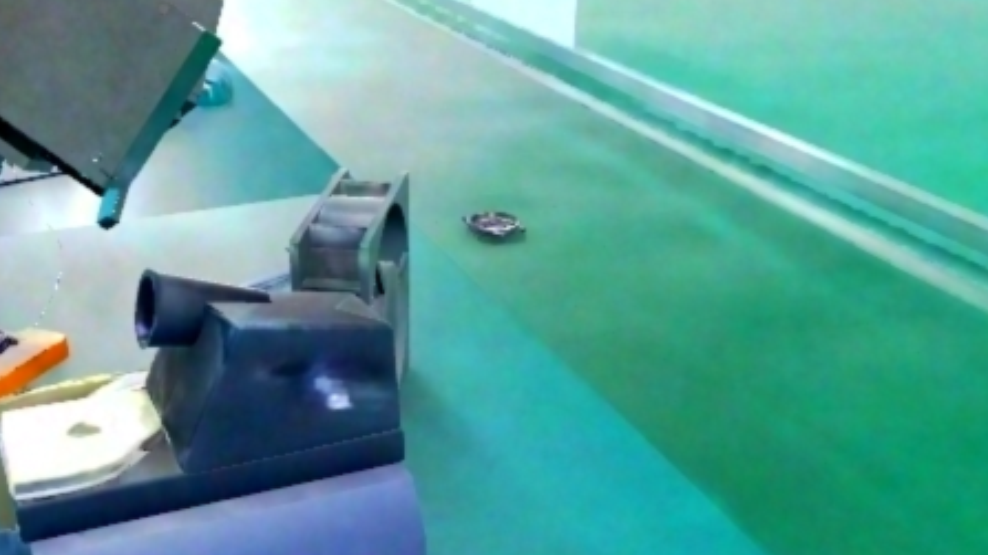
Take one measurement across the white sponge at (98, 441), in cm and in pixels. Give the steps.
Real span: about 5.8 cm
Opposite edges: (5, 457), (164, 431)
Span in the image = sqrt((164 - 5)^2 + (457 - 431)^2) = 161 px
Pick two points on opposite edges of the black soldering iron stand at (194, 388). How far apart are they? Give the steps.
Real span: about 8.6 cm
Opposite edges: (170, 274), (219, 501)
Span in the image = sqrt((219 - 170)^2 + (501 - 274)^2) = 232 px
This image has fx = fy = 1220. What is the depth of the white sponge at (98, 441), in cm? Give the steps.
Depth = focal length * real span / span in the image = 1220 * 5.8 / 161 = 44.0 cm
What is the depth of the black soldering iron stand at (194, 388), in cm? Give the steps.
Depth = focal length * real span / span in the image = 1220 * 8.6 / 232 = 45.2 cm
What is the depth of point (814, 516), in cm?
62.9
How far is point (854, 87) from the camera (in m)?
1.433
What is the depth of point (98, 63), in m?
0.524
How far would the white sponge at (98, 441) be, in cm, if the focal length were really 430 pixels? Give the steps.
Depth = focal length * real span / span in the image = 430 * 5.8 / 161 = 15.5 cm
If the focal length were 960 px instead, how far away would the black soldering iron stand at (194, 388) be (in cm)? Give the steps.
Depth = focal length * real span / span in the image = 960 * 8.6 / 232 = 35.6 cm
